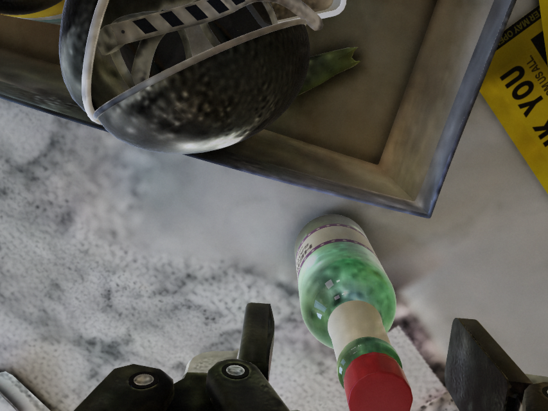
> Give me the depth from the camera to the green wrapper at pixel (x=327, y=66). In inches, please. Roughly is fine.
13 in, roughly.
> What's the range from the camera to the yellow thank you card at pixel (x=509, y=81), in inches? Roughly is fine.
Somewhere near 14 in.
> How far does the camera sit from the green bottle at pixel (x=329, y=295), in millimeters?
It's about 268 mm away.
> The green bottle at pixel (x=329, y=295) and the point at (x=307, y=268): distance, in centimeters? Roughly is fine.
Somewhere around 3 cm.
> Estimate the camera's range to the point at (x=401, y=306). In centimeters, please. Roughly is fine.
The point at (x=401, y=306) sits about 39 cm away.
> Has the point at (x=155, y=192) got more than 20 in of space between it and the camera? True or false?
False
